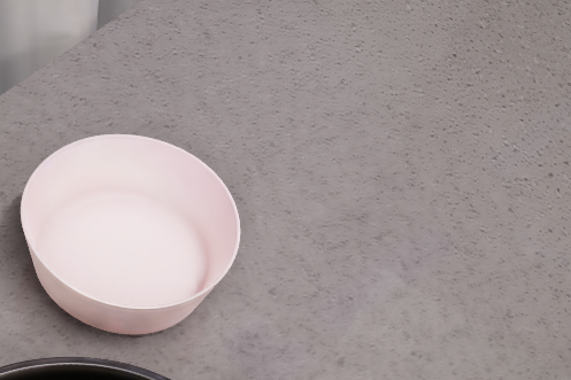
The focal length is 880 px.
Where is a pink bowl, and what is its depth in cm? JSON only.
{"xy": [129, 261], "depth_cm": 50.5}
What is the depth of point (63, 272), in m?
0.49
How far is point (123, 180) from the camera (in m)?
0.52
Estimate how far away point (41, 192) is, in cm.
48.4
